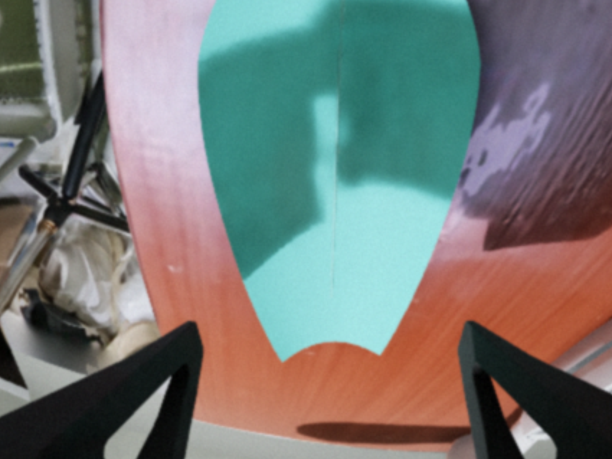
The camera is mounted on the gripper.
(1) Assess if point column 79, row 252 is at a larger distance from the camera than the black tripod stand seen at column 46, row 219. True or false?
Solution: true
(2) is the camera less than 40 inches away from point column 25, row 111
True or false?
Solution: true
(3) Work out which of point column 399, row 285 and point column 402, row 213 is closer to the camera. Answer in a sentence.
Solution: Point column 402, row 213 is nearer the lens.
